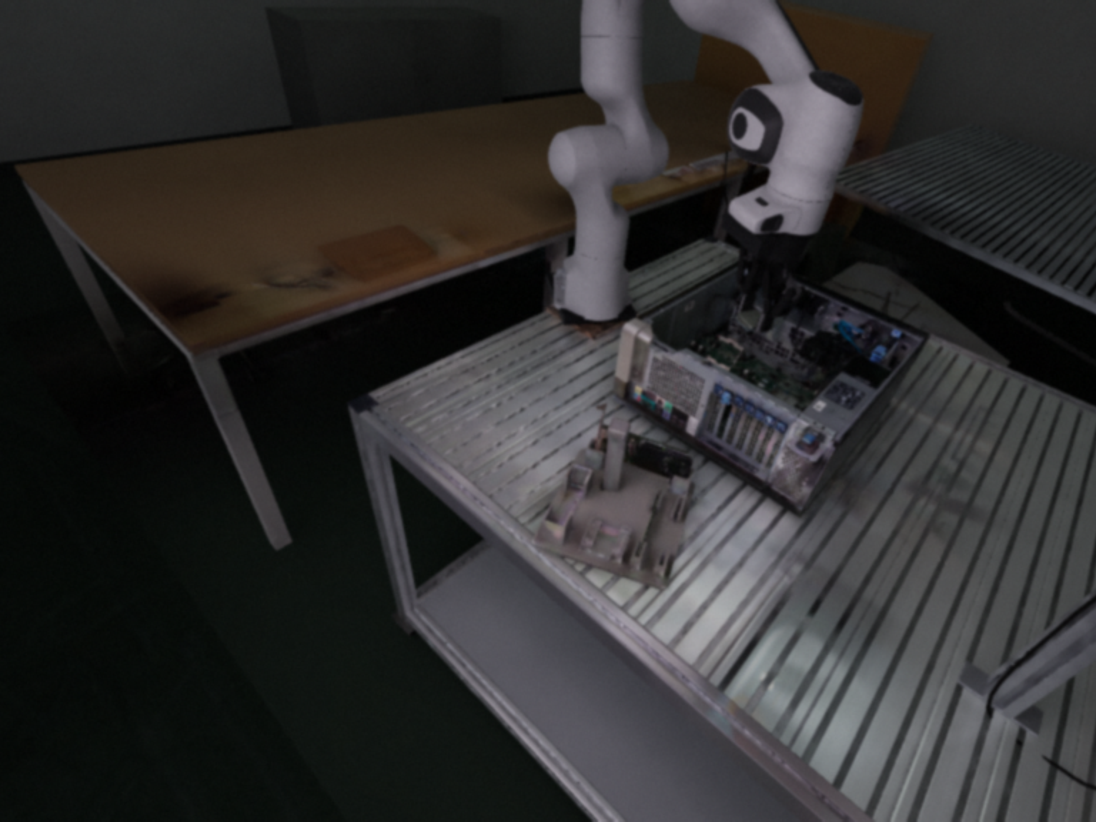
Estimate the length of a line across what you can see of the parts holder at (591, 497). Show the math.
Physical size ≈ 20.7 cm
Edges: (563, 478), (686, 520)
Size in the image = √((686 − 563)² + (520 − 478)²) = 130 px
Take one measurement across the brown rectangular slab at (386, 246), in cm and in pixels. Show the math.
Physical size ≈ 26.2 cm
Edges: (332, 261), (420, 237)
Size in the image = √((420 − 332)² + (261 − 237)²) = 91 px
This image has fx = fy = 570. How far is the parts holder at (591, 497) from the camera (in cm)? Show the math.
Depth = focal length × physical size / size in the image = 570 × 20.7 / 130 = 90.8 cm
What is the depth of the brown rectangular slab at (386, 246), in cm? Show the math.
Depth = focal length × physical size / size in the image = 570 × 26.2 / 91 = 164.1 cm
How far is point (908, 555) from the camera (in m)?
0.929
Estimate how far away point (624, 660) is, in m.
0.773
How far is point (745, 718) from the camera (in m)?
0.705
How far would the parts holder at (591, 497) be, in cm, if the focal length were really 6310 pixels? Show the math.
Depth = focal length × physical size / size in the image = 6310 × 20.7 / 130 = 1004.7 cm
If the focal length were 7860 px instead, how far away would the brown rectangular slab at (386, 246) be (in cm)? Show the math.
Depth = focal length × physical size / size in the image = 7860 × 26.2 / 91 = 2263.0 cm
